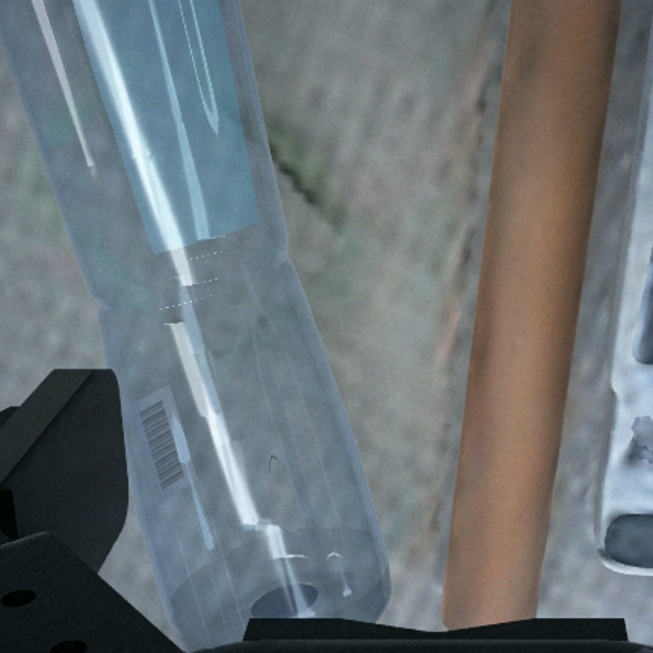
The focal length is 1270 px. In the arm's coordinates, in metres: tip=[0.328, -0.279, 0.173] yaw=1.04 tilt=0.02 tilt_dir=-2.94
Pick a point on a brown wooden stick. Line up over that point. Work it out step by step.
Brown wooden stick: at (534, 108)
Going straight down, the gripper lands at: (480, 154)
Error right in the image: about 0.015 m
Error up in the image: about 0.017 m
Image right, in the arm's axes = (cos(yaw), sin(yaw)) = (cos(1.04), sin(1.04)) = (0.506, 0.862)
Image up, in the arm's axes = (-sin(yaw), cos(yaw)) = (-0.862, 0.506)
Move = error right * image right + error up * image up = 0.015 * (0.506, 0.862) + 0.017 * (-0.862, 0.506) = (-0.007, 0.022) m
Goal = tip + move = (0.328, -0.279) + (-0.007, 0.022) = (0.321, -0.257) m
Distance to move = sqrt((-0.007)^2 + 0.022^2) = 0.023 m
Lined up before the move (within 0.02 m)? 0.023 >= 0.02, so no
